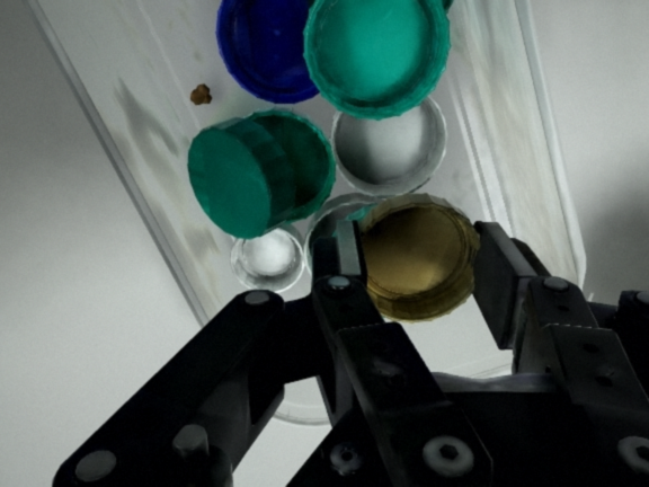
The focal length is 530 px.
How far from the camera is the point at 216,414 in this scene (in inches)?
3.66

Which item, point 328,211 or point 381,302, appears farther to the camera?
point 328,211

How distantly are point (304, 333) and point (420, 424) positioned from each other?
47 mm

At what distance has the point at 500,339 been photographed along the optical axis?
13.7cm

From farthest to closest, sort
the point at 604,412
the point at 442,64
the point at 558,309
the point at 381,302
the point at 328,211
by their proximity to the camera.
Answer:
1. the point at 328,211
2. the point at 381,302
3. the point at 442,64
4. the point at 558,309
5. the point at 604,412

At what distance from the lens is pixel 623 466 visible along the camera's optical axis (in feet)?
0.22

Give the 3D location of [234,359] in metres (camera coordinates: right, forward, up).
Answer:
(-0.016, 0.097, -0.021)

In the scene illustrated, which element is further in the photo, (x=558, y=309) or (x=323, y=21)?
(x=323, y=21)

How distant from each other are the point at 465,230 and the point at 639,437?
0.326 ft

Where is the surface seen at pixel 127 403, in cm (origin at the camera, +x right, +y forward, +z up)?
(-3.2, 8.7, -2.6)

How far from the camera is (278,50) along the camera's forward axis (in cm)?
17.8

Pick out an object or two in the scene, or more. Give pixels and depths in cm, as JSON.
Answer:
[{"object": "green cap", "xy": [241, 168], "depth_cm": 16.7}]

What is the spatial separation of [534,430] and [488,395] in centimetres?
1.0

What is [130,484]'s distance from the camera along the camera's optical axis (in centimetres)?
7.3

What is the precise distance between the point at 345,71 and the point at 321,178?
4.6cm

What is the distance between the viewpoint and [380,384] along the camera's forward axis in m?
0.08

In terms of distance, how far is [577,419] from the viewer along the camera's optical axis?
0.255 feet

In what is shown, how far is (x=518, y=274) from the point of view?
0.13 meters
